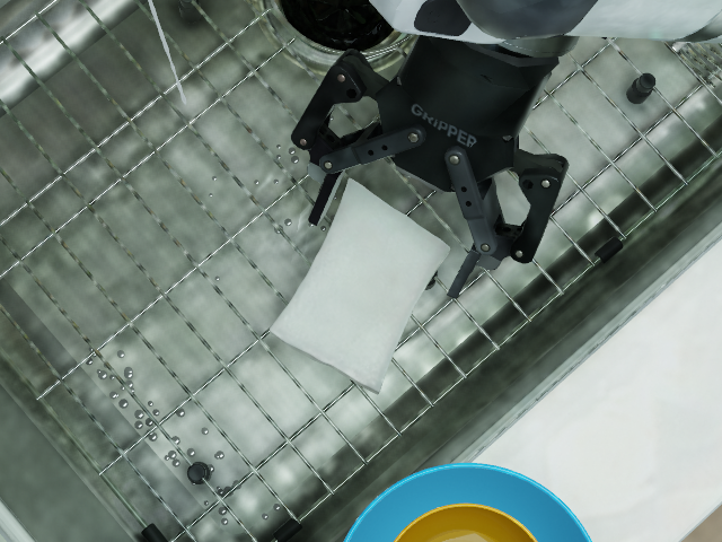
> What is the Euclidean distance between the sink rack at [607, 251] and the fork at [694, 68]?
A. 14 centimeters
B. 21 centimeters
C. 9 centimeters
A
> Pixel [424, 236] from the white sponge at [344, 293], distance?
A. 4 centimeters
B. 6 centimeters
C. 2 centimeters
B
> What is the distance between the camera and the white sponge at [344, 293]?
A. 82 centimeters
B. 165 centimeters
A
